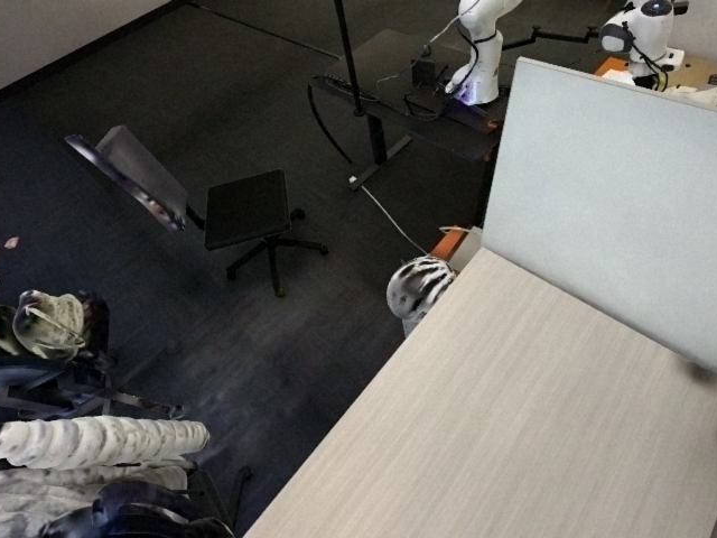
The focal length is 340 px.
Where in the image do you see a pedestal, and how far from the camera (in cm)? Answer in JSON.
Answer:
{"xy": [446, 242], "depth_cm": 131.6}

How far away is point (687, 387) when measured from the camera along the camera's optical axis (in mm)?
773

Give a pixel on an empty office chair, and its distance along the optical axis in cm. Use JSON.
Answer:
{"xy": [119, 150], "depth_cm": 133.1}

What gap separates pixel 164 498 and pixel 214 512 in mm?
304

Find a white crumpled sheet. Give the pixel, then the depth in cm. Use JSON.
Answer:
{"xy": [714, 98], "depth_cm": 116.4}

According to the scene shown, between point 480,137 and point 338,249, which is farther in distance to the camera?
point 338,249

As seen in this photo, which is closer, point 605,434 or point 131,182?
point 605,434

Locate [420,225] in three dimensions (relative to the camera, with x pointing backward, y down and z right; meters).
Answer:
(-2.074, -0.265, 0.388)

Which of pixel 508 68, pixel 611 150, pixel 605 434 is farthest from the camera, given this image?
pixel 508 68

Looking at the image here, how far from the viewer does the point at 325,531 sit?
77.9 centimetres

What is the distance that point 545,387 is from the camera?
0.836m

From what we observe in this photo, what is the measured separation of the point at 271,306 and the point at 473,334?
4.312ft

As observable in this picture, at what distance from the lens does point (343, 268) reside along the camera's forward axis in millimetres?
2019

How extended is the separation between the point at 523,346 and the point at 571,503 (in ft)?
1.153

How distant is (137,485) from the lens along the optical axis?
2.706ft

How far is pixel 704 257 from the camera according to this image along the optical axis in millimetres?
629

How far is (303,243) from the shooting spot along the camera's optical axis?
203.5 centimetres

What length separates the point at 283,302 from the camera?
1.977 m

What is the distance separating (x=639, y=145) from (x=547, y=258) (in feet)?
1.337

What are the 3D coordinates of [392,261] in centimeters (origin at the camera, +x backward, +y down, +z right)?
(-197.9, -4.3, 20.6)
